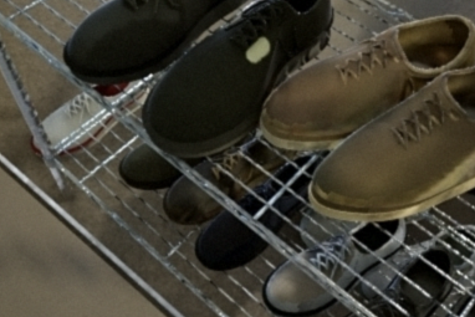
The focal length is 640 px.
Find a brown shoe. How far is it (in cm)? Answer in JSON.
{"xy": [455, 129], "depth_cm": 69.3}
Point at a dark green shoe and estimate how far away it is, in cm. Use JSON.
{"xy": [214, 82], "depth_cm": 75.4}
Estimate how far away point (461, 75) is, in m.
0.756
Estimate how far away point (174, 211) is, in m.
1.160
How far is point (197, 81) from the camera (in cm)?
75.9
